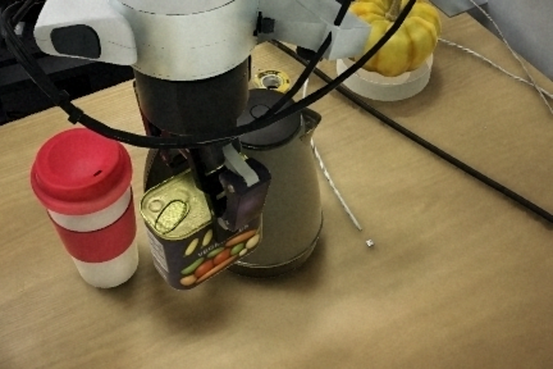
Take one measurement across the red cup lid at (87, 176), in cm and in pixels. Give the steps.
Actual size ≈ 9.0 cm
Opposite edges: (35, 155), (124, 192)
Size in the image = sqrt((124 - 35)^2 + (192 - 155)^2) = 96 px
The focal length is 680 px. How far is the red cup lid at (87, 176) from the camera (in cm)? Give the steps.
Distance = focal length * actual size / size in the image = 680 * 9.0 / 96 = 63.8 cm
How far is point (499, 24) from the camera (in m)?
1.044
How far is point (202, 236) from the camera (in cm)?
52.8
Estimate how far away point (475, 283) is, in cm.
73.8
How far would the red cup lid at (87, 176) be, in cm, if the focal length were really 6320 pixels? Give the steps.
Distance = focal length * actual size / size in the image = 6320 * 9.0 / 96 = 592.5 cm
